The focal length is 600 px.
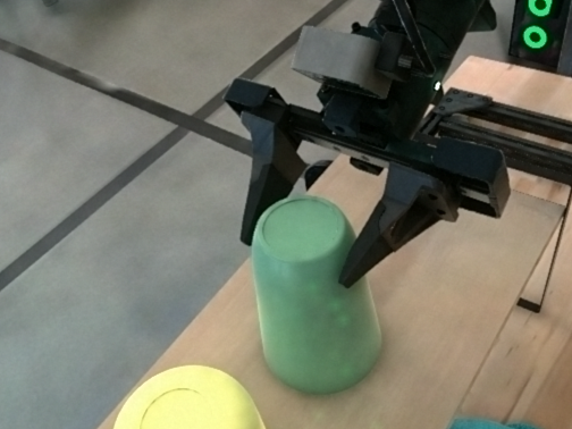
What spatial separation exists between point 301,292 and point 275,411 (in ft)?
0.359

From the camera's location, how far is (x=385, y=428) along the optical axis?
380mm

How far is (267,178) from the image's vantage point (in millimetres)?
364

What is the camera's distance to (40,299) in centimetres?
176.7

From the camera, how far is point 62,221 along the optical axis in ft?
6.534

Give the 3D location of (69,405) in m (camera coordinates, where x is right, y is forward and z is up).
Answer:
(-0.553, 1.504, -0.489)

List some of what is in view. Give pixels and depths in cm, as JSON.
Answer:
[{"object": "green cup", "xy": [321, 345], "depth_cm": 36.6}]

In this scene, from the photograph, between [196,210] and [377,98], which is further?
[196,210]

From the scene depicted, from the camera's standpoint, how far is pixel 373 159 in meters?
0.351

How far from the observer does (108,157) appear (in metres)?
2.204

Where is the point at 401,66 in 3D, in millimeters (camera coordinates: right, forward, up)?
(57, 296, 73)

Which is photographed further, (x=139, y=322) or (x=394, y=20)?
(x=139, y=322)

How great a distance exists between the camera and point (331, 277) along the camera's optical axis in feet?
1.093

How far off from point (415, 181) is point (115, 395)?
4.537 feet

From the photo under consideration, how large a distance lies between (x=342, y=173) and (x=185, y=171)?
158.5cm

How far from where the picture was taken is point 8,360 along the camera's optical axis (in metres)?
1.629

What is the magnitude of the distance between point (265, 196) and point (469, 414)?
0.301 metres
